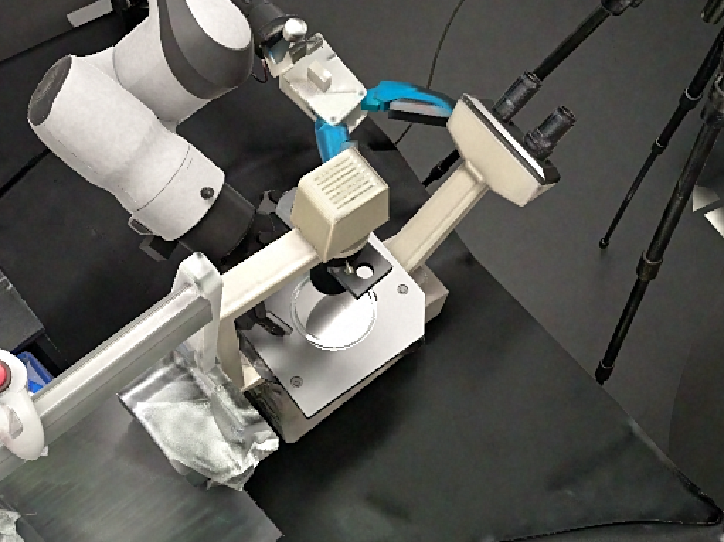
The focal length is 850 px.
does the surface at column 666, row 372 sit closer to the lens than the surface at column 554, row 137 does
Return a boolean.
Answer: False
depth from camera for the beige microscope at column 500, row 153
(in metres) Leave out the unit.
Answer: 0.89
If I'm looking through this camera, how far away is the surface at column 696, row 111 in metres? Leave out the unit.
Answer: 2.20
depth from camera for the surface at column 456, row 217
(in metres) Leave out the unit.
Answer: 0.93
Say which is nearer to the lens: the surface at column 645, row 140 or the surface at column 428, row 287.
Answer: surface at column 428, row 287
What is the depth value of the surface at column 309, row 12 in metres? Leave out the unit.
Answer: 2.22
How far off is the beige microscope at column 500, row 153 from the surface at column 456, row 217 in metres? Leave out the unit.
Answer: 0.09
